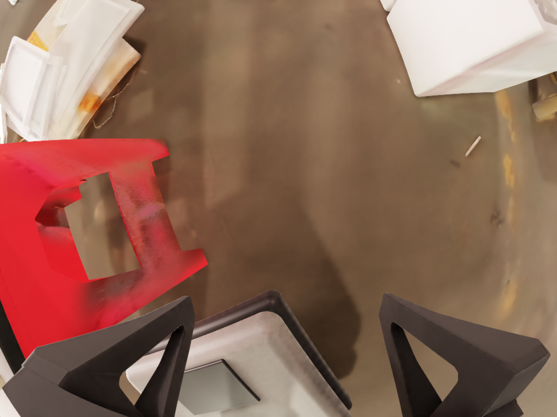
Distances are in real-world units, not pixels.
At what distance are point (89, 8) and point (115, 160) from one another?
0.589 metres

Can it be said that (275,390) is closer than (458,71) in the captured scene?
No

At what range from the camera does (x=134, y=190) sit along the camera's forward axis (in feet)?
1.320

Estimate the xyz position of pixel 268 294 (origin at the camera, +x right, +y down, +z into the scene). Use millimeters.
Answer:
(-22, 192, 541)

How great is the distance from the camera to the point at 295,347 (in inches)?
18.35

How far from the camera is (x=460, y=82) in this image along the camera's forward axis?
1.383 ft

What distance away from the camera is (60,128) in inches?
20.13

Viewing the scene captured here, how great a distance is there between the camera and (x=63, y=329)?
183 millimetres

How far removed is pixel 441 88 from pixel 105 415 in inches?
27.05

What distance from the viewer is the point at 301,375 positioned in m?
0.451

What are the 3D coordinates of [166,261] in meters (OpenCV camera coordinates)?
(-0.211, 0.100, 0.439)

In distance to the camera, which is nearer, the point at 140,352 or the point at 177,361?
the point at 140,352

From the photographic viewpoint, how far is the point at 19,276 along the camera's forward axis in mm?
151

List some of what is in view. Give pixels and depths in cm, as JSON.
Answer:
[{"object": "lid", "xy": [28, 74], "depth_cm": 42.2}]

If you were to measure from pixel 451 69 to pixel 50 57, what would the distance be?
1.018 metres

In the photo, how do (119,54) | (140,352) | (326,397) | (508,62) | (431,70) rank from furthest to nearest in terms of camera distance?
(119,54), (326,397), (431,70), (508,62), (140,352)

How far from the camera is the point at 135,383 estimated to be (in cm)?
46.6

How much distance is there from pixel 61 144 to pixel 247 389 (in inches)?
22.34
